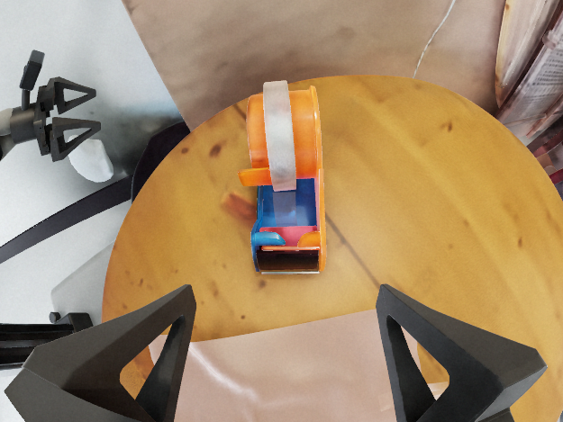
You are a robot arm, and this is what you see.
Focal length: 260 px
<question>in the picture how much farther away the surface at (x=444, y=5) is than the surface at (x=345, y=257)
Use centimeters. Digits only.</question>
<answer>13.8</answer>
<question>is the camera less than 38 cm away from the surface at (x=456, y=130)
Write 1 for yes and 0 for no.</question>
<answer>1</answer>
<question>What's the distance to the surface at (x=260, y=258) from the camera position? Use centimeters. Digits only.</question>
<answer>20.5</answer>
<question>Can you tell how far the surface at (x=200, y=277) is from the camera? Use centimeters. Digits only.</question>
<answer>23.7</answer>
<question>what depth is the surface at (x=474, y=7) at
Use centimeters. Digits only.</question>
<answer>36.9</answer>
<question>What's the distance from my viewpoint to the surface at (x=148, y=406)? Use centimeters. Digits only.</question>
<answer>7.2</answer>
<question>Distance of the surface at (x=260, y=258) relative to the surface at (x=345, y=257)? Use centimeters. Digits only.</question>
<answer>8.1</answer>
